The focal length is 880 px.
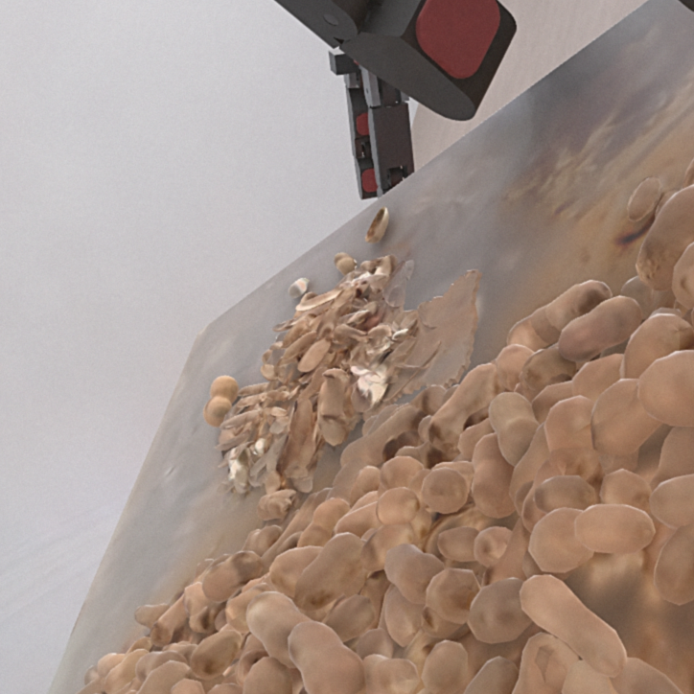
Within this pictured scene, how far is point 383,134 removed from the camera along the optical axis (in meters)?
0.979

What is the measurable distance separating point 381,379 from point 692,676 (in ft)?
0.779

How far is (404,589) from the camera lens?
0.236 m

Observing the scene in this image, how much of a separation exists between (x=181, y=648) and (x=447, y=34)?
288 mm

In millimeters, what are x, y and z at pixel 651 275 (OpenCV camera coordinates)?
(85, -20, 246)

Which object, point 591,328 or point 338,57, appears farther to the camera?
point 338,57

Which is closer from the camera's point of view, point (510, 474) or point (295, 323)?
point (510, 474)

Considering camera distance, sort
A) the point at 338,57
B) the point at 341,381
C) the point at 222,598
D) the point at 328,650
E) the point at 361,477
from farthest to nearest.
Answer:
the point at 338,57
the point at 341,381
the point at 222,598
the point at 361,477
the point at 328,650

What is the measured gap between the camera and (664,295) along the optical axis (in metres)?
0.251

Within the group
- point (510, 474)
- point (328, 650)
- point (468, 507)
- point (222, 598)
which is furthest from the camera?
point (222, 598)

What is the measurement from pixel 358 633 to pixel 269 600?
0.094ft

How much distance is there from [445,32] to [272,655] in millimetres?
219

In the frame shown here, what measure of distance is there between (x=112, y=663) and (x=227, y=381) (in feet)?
0.576

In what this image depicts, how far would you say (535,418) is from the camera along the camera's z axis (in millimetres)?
252

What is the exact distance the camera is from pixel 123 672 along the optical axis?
1.425ft

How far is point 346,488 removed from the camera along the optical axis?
1.191 ft

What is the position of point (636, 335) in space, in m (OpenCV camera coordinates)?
(0.067, -0.002, 0.203)

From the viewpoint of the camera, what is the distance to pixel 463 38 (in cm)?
32.2

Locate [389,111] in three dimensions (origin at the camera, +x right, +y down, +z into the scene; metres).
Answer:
(0.047, -0.256, 0.970)

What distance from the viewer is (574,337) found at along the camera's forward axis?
0.265m

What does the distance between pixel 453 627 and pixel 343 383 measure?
206 mm

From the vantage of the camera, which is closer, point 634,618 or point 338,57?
point 634,618

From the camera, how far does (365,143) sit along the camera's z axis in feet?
3.687
